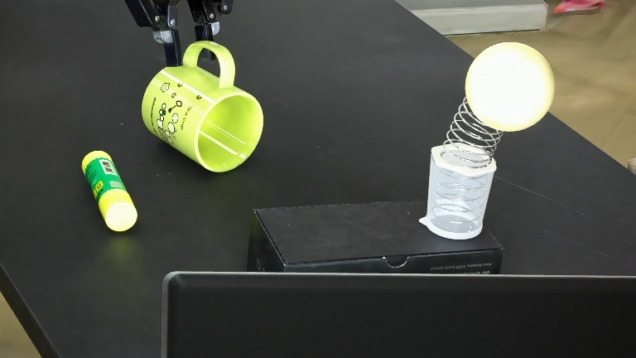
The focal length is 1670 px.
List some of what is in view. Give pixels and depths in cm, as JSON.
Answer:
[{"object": "black box", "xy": [363, 222], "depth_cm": 145.5}, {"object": "yellow ball", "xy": [512, 70], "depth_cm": 134.5}, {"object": "yellow green mug", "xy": [189, 125], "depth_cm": 164.7}, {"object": "glue stick", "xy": [95, 161], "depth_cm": 161.4}]

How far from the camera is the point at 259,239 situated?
4.721 ft

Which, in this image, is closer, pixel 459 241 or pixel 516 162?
pixel 459 241

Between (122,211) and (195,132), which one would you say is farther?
(195,132)

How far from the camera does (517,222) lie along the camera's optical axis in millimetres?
1649

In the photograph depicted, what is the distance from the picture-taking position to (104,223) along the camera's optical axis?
1.566 metres

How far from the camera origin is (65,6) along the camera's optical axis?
6.721ft

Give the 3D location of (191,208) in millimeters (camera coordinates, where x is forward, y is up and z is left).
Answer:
(1609, -28, 122)

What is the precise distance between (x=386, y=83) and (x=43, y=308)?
2.089 feet

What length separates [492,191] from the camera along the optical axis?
1.705 metres

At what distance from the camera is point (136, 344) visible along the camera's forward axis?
1386 mm

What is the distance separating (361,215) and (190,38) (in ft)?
1.957

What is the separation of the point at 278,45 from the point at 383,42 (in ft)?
0.438

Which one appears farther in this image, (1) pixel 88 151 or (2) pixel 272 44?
(2) pixel 272 44

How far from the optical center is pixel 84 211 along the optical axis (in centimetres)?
158.2

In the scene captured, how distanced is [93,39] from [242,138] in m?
0.339

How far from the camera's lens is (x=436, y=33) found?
208.7cm

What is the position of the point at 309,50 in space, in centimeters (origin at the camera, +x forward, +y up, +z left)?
(199.8, 15.4, 1.0)
